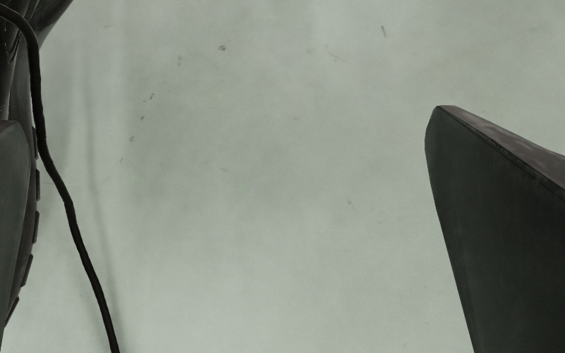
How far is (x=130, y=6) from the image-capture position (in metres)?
0.446

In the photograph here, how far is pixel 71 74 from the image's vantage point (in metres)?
0.416

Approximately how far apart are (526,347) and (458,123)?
4.5 cm

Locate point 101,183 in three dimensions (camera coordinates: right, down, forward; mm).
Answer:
(-102, 4, 383)

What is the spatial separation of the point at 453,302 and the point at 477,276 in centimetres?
25.1

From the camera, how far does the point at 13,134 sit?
0.142 m

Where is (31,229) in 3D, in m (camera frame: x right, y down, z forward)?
(-0.105, 0.022, 0.285)

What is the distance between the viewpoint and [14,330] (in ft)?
1.114

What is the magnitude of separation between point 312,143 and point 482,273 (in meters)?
0.283

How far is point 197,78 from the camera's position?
425mm

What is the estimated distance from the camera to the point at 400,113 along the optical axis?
428mm

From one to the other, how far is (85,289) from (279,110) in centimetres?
15.4

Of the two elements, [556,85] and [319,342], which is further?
[556,85]

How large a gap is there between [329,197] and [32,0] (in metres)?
0.200

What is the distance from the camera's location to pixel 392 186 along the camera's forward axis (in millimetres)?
404

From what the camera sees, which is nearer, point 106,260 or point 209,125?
point 106,260

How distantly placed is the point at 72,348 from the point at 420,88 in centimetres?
25.5

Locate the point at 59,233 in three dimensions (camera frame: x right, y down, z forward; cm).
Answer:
(-12.0, 3.1, 36.7)

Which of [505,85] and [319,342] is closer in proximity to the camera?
[319,342]

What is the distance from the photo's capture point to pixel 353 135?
41.7cm

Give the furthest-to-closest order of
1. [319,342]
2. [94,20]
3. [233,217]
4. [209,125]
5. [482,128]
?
[94,20] → [209,125] → [233,217] → [319,342] → [482,128]

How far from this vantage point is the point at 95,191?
0.381 metres

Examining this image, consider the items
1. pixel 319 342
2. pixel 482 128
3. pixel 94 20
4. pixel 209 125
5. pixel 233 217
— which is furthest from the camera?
pixel 94 20
